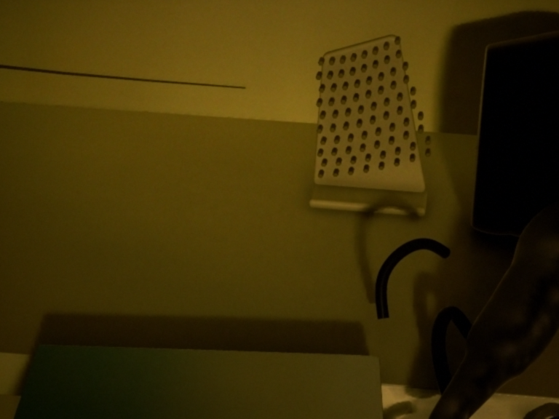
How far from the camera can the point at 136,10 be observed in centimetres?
84.2

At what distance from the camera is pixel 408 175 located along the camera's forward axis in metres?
0.753

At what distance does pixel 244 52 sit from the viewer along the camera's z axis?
843mm

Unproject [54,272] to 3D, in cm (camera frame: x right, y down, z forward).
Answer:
(-9.9, 2.8, 67.0)

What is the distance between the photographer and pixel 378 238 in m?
0.715

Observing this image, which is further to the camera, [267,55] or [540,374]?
[267,55]

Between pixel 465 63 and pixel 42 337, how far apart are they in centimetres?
31.9

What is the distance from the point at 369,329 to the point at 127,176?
0.635 ft

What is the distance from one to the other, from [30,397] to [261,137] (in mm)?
317

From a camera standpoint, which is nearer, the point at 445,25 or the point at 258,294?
the point at 258,294

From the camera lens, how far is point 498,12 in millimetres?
817

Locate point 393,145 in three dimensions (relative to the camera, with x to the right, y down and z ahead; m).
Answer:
(0.056, -0.032, 0.747)

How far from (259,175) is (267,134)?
60 millimetres

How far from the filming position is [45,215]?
0.726 m

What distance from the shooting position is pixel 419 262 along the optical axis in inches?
27.26

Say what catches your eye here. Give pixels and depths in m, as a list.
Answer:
- brush [357, 109]: 0.742 m

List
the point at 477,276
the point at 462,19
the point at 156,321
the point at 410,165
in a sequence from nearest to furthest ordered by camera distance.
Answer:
the point at 156,321 < the point at 477,276 < the point at 410,165 < the point at 462,19

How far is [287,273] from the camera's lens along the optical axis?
677 mm
